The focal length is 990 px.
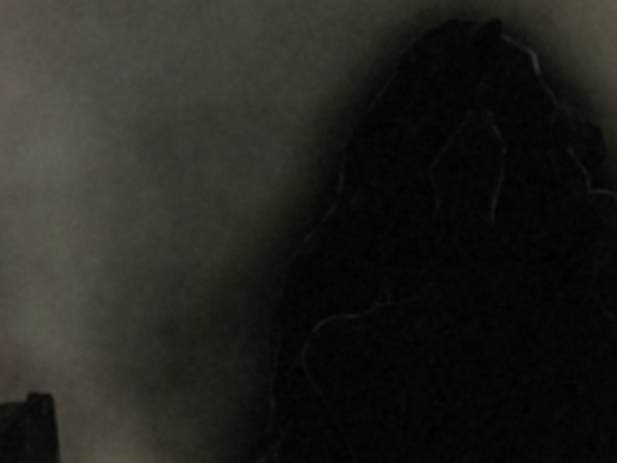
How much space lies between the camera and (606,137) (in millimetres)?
95

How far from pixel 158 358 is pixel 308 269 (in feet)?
0.09

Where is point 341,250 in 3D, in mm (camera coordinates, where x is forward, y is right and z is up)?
(87, 3, -2)

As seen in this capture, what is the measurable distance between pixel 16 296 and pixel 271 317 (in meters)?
0.03

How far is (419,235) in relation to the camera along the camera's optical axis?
0.270 ft

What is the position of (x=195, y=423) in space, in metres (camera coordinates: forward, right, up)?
(0.109, -0.012, -0.020)

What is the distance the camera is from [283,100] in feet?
0.32

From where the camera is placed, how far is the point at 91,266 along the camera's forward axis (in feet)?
0.34

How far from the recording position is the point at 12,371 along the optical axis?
0.360 feet

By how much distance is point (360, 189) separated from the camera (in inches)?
3.45

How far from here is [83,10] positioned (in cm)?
9.7

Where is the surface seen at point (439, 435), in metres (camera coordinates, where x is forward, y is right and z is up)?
(0.074, 0.010, -0.015)

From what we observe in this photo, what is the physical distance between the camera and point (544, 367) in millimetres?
79

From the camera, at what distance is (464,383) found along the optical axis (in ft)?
0.25

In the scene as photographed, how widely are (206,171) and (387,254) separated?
2.6 cm
